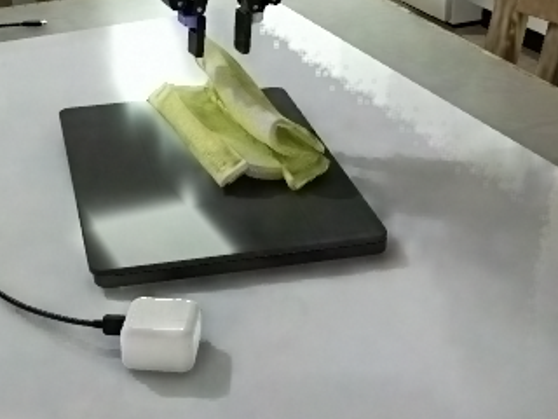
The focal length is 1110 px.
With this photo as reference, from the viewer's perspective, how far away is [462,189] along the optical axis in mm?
911

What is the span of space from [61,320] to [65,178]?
23.5 centimetres

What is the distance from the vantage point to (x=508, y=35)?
1239mm

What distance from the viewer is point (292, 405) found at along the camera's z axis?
0.66 m

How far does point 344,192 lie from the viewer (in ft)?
2.85

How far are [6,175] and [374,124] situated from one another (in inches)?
13.26

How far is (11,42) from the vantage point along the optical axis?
1235mm

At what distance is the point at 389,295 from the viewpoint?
0.77 metres

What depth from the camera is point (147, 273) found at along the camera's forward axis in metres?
0.77

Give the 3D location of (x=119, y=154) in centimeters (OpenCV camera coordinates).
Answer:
(-13.5, -4.6, 93.2)

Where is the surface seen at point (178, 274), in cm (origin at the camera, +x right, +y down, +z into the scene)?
(-7.0, 4.5, 77.9)

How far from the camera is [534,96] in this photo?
3.605ft
